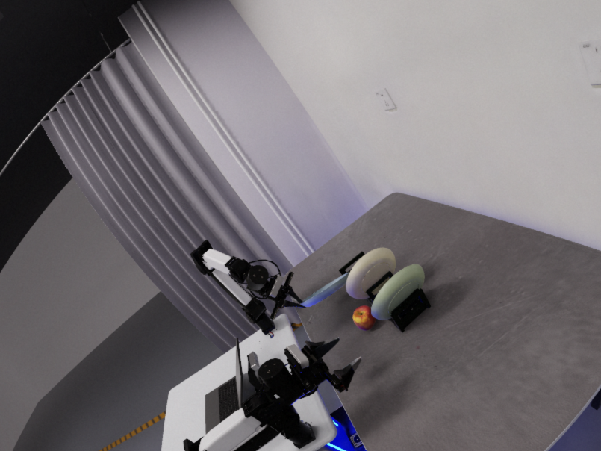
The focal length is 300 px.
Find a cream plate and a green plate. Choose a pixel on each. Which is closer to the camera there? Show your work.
Cream plate: pixel (385, 262), depth ≈ 93.1 cm
Green plate: pixel (390, 294), depth ≈ 74.6 cm
Compare the depths: 74.6 < 93.1
Closer: green plate
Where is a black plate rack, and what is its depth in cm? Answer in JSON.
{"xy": [422, 303], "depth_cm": 81.8}
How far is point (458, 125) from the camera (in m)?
0.84
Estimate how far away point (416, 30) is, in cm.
69.8
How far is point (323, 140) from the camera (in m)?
2.15
